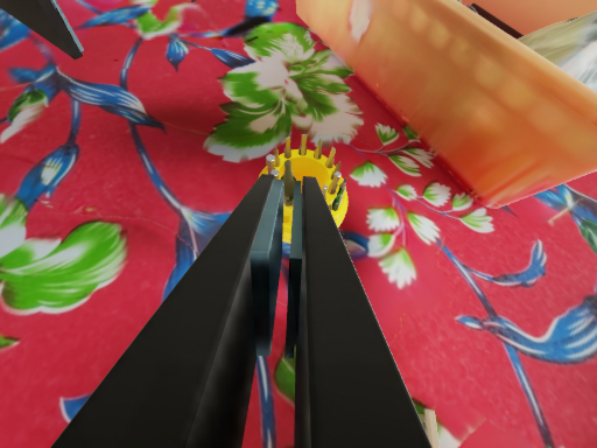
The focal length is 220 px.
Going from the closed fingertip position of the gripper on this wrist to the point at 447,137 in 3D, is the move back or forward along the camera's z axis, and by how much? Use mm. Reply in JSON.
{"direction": "forward", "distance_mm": 63}

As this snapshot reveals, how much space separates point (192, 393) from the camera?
0.056 feet

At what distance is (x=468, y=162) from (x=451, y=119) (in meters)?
0.028

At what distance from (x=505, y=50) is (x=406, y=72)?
61 millimetres

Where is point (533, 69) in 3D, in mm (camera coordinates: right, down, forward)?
(91, -60, 85)

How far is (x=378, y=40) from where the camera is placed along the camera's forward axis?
0.493 ft

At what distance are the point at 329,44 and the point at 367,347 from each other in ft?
0.816

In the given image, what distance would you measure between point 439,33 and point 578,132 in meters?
0.079

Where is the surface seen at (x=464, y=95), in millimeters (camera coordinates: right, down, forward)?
(89, -69, 118)

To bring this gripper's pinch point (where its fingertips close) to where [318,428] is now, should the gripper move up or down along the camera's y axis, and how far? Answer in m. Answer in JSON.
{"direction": "down", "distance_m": 0.016}

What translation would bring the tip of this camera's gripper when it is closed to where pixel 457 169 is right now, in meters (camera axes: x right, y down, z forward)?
(0.107, -0.033, 0.067)

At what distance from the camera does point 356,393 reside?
0.059 feet

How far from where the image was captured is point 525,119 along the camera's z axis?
0.100 m

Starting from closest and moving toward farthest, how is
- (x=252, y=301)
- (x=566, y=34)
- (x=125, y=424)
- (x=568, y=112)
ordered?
(x=125, y=424) < (x=252, y=301) < (x=568, y=112) < (x=566, y=34)

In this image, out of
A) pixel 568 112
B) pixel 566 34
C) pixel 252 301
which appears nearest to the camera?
pixel 252 301

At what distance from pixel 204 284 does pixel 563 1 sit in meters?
0.345

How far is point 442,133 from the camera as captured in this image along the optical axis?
139mm

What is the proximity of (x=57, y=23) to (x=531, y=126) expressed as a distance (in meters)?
0.210

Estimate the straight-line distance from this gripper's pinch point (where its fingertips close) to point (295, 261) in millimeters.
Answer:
41

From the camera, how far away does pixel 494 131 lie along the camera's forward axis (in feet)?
0.370

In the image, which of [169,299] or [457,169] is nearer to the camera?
[169,299]

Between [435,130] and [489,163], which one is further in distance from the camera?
[435,130]

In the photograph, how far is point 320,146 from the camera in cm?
10.9

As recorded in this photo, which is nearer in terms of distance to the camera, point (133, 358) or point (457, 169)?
point (133, 358)

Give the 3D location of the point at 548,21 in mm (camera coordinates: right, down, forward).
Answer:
(223, -180, 195)

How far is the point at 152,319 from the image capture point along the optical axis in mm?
23

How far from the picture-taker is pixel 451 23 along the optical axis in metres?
0.102
